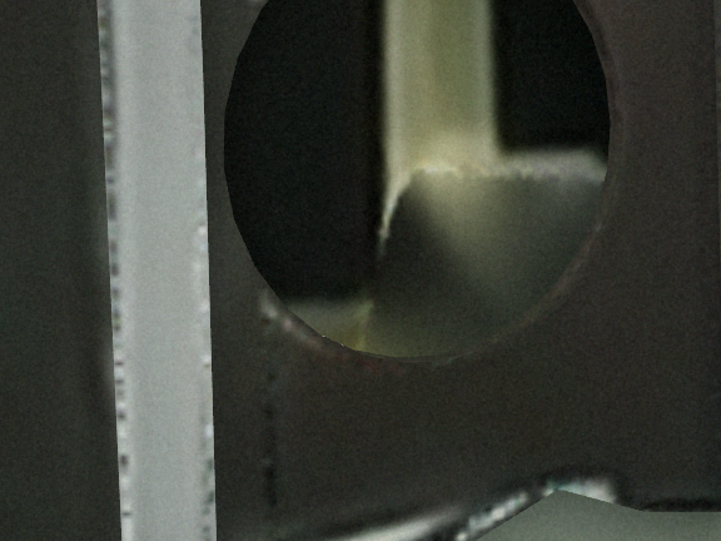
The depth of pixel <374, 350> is 108 mm.
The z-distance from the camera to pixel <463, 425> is 98 mm.
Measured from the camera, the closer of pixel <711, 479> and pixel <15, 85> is pixel <15, 85>.
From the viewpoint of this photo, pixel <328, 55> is 102 mm away.
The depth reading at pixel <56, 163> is 80 mm.
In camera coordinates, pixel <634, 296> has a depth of 103 mm.
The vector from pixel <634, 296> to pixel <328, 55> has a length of 36 mm.
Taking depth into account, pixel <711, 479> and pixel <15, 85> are 77 mm apart.
